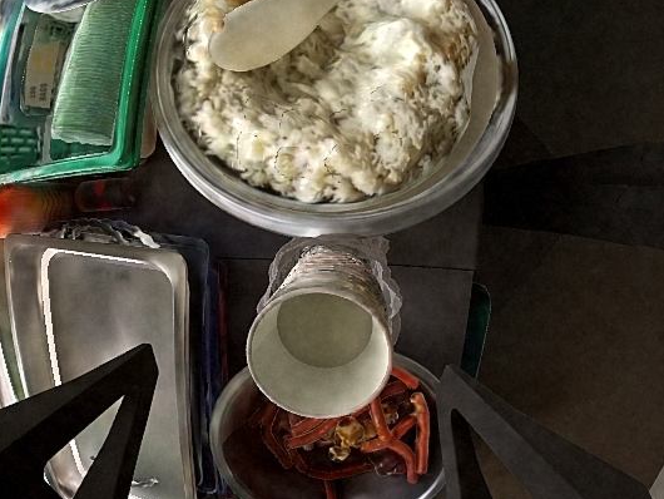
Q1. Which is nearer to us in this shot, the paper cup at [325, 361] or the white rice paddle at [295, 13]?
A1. The paper cup

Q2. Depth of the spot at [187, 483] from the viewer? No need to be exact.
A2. 14 inches

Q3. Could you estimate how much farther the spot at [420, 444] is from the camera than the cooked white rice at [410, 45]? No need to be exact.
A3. 6 inches

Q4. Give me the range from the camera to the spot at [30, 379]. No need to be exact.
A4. 15 inches

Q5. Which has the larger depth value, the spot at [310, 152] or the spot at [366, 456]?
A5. The spot at [366, 456]

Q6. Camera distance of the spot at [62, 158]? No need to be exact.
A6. 16 inches

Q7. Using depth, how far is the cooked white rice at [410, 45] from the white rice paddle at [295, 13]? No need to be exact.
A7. 5 inches

